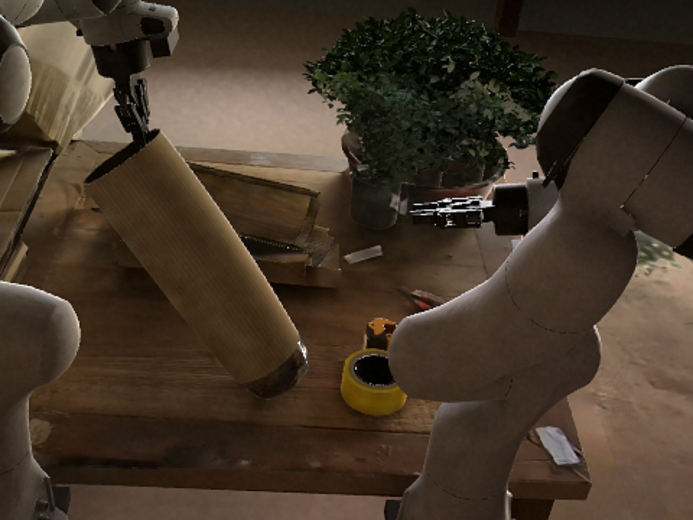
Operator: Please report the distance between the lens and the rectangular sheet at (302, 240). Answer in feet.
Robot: 6.2
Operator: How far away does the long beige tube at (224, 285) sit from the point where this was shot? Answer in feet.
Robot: 4.6
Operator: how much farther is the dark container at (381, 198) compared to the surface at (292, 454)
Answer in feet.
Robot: 1.6
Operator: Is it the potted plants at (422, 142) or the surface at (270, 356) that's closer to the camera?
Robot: surface at (270, 356)
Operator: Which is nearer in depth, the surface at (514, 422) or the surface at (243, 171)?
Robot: surface at (514, 422)
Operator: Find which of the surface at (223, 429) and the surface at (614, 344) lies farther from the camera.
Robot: surface at (614, 344)
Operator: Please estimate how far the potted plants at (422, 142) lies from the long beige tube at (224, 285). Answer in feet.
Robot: 2.2
